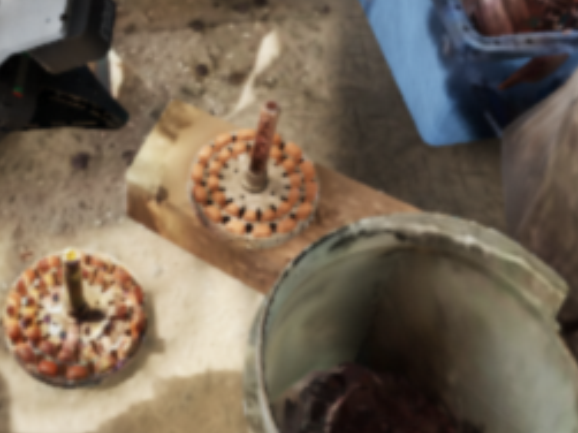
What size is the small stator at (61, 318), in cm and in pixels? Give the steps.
Physical size: about 13.3 cm
Opposite edges: (2, 318), (147, 318)
Apparent size = 147 - 2 = 145 px
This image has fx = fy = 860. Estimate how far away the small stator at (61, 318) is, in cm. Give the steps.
Depth = focal length * physical size / apparent size = 860 * 13.3 / 145 = 78.9 cm
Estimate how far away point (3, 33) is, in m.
0.47
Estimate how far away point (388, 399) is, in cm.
74.0
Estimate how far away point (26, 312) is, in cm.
78.4
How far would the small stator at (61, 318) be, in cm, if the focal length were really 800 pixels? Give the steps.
Depth = focal length * physical size / apparent size = 800 * 13.3 / 145 = 73.4 cm
